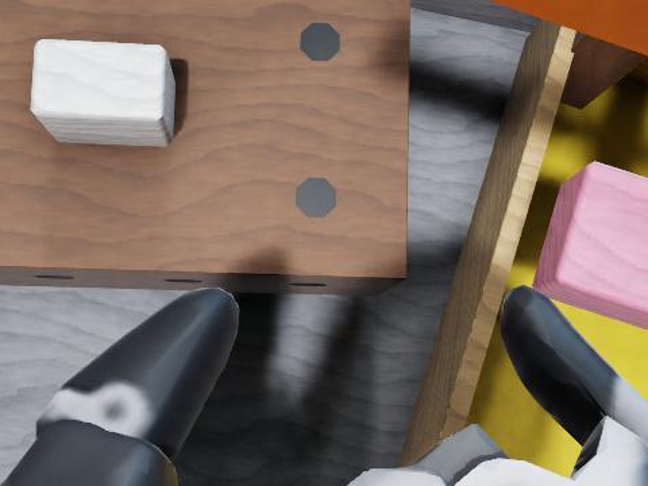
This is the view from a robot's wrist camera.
Q: I want to know how far the pink block at (597, 258) is from the camera.
A: 17.0 centimetres
Q: Report the depth value at point (111, 473).
A: 11.3 centimetres
Q: How far off is point (0, 50) from the pink block at (597, 258)?
A: 13.5 centimetres
Q: Tell which is farther away: point (496, 24) or point (78, 473).
A: point (496, 24)
